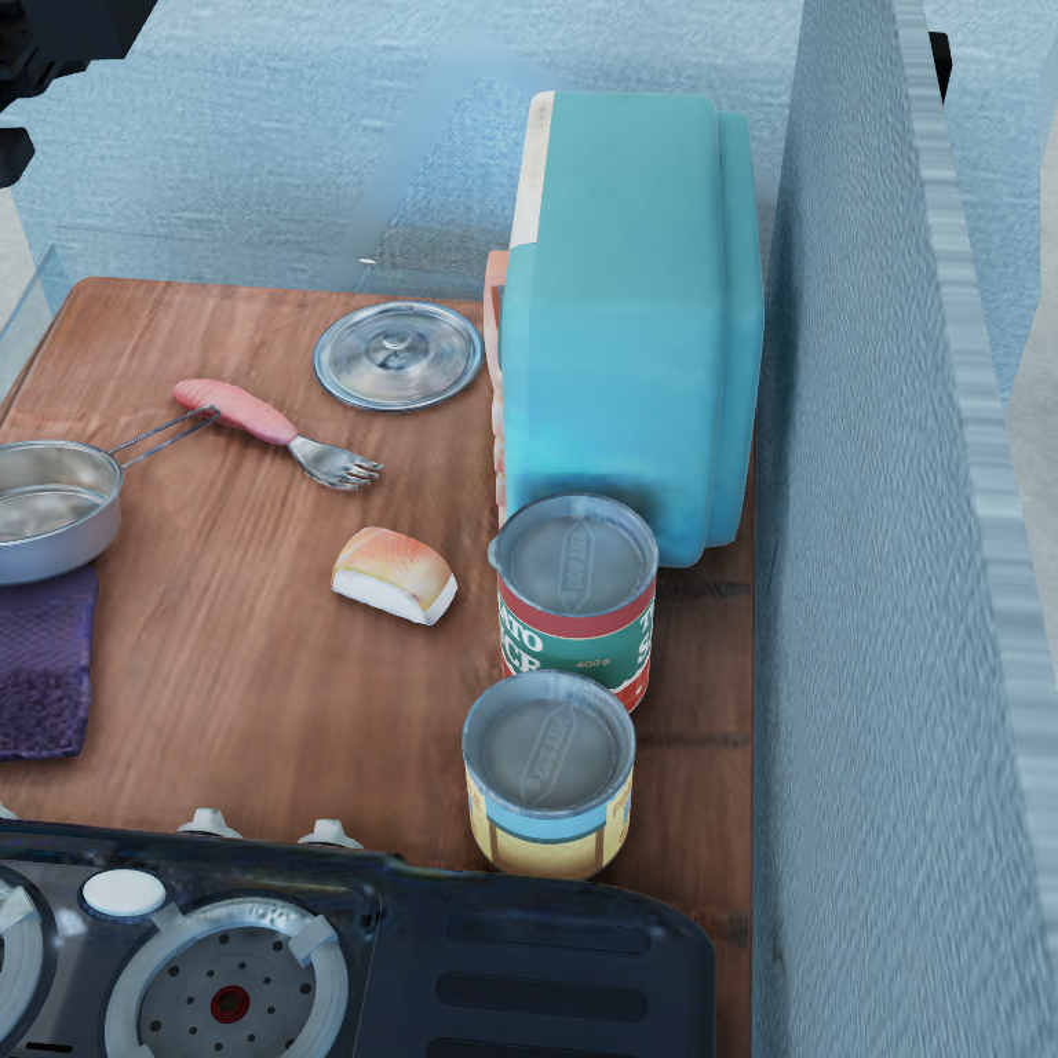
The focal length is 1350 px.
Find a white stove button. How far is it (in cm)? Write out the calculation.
Pixel: (113, 890)
Opposite edges: (82, 892), (164, 892)
Apparent size = 164 - 82 = 82 px
Physical size ≈ 3.0 cm
Distance from the camera = focal length * physical size / apparent size = 1350 * 3.0 / 82 = 49.4 cm
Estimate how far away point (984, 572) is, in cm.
23.9
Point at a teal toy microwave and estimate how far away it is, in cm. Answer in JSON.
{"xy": [648, 380], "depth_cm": 55.0}
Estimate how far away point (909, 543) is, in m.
0.31
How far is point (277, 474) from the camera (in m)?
0.70
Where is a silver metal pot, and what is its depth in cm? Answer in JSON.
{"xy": [42, 482], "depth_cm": 69.3}
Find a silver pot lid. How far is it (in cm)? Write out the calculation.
Pixel: (394, 371)
Opposite edges: (313, 356), (484, 356)
Apparent size = 484 - 313 = 171 px
Physical size ≈ 9.6 cm
Distance from the camera = focal length * physical size / apparent size = 1350 * 9.6 / 171 = 75.8 cm
